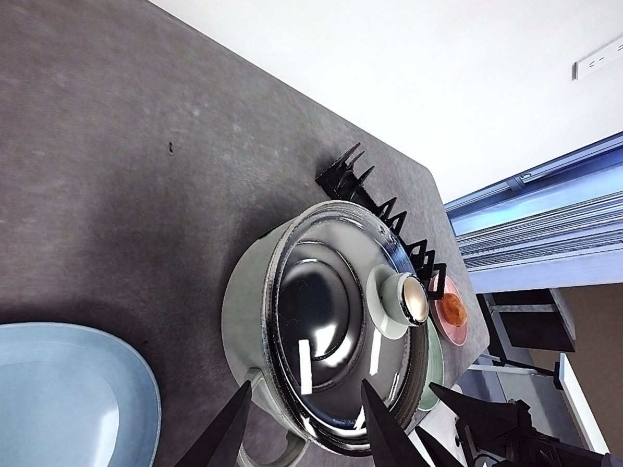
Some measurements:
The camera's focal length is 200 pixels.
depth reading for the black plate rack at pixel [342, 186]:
46.4 cm.
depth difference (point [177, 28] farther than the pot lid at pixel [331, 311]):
17.8 cm.
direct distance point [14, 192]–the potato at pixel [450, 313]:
80.7 cm.
